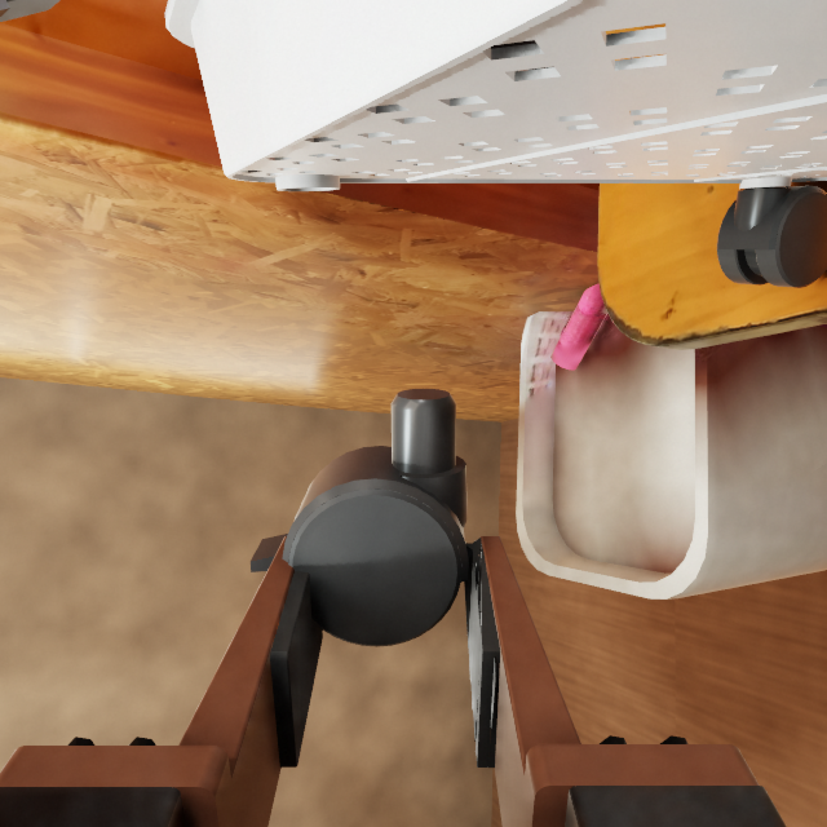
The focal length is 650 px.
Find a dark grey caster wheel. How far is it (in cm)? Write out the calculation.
Pixel: (407, 570)
Edges: (315, 623), (456, 456)
Size in pixels = √((456 − 315)² + (623 − 456)²) = 219 px
Actual size ≈ 4.4 cm
Depth = focal length × actual size / size in pixels = 650 × 4.4 / 219 = 13.1 cm
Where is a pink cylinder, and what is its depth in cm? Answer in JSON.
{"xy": [588, 312], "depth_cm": 67.7}
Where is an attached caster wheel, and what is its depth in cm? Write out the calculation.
Pixel: (755, 250)
Edges: (772, 187), (772, 283)
Size in pixels = 283 − 187 = 96 px
Actual size ≈ 3.5 cm
Depth = focal length × actual size / size in pixels = 650 × 3.5 / 96 = 23.7 cm
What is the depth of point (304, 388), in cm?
115.9
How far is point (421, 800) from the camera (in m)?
1.42
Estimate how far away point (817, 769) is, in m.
0.84
